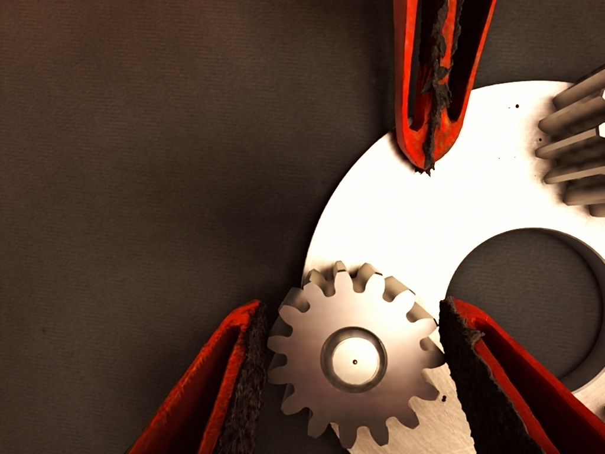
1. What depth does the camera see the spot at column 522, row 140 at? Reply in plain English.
Roughly 10.7 centimetres from the viewpoint.
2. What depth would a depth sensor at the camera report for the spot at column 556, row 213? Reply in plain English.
The camera is 10.6 centimetres from the spot at column 556, row 213.
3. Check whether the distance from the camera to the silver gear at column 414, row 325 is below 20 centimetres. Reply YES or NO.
YES
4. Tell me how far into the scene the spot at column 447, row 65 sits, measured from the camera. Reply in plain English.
Around 8.6 centimetres.
